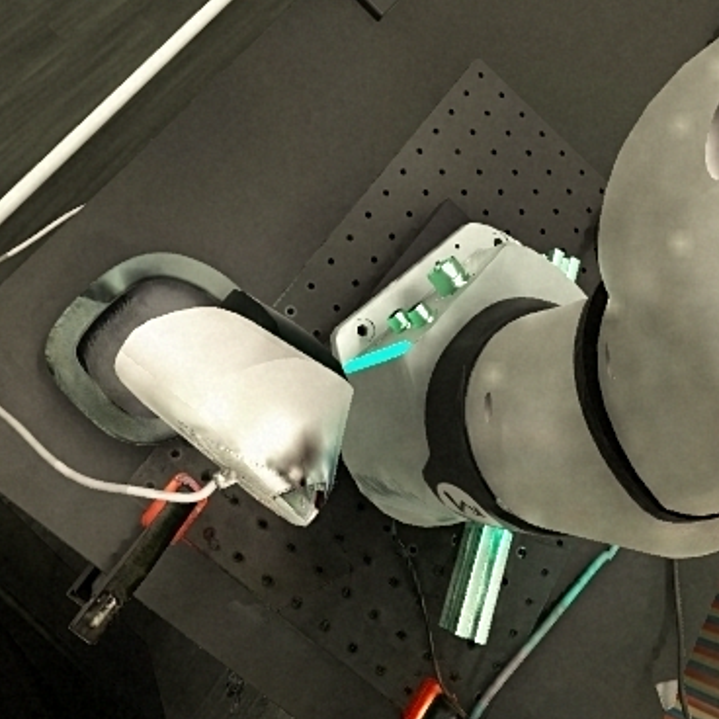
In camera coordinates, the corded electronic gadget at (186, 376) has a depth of 263 millimetres.
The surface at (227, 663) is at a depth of 466 millimetres.
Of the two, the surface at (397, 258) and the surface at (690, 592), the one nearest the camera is the surface at (397, 258).
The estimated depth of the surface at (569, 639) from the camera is 565 millimetres.
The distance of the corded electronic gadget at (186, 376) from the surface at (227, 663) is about 279 millimetres.
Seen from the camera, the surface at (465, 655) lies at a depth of 517 millimetres.
